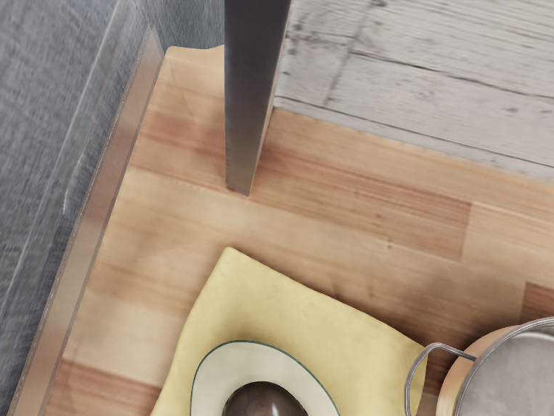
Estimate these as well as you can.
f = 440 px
sensor-to-spot at (500, 248) distance - 8.6 inches
sensor-to-spot at (155, 313) distance - 7.9 inches
sensor-to-spot at (519, 409) distance - 8.0 inches
sensor-to-spot at (303, 200) distance - 8.4 inches
sensor-to-spot at (544, 232) distance - 8.7 inches
sensor-to-spot at (177, 133) distance - 8.5 inches
the spot at (529, 300) distance from viewpoint - 8.4 inches
